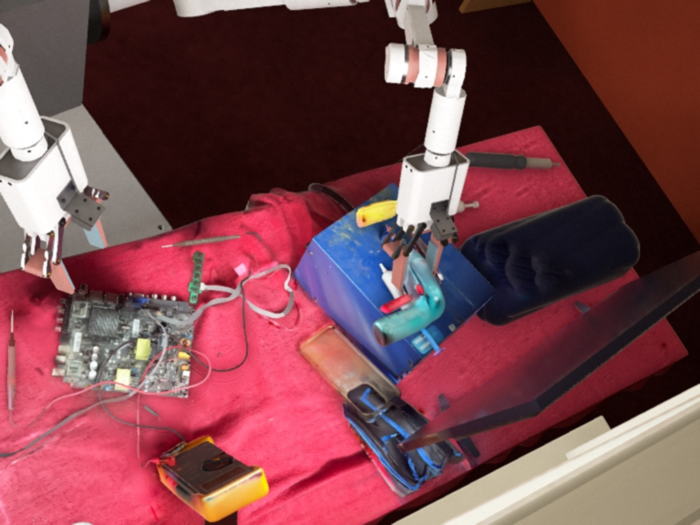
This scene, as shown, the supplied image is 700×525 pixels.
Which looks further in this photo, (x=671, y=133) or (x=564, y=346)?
(x=671, y=133)

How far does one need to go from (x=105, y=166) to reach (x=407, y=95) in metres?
1.22

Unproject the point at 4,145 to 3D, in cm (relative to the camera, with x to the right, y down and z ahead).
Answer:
(-71.0, -24.0, 170.5)

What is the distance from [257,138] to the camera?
2.41 meters

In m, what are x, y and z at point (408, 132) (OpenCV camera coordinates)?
(0.185, -0.408, 2.613)

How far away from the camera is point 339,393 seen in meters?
1.27

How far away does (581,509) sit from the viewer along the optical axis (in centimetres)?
15.2

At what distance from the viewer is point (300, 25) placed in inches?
105.55

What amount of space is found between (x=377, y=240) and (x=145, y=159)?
1177mm

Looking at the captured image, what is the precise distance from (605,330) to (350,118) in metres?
1.59

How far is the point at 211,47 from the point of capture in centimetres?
251.9

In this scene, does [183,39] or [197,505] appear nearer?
[197,505]

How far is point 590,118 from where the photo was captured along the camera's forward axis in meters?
2.92

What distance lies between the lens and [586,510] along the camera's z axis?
0.498 feet

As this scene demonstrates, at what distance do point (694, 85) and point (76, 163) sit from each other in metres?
2.30

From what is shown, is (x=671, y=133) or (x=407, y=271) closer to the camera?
(x=407, y=271)

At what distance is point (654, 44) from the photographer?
107.21 inches
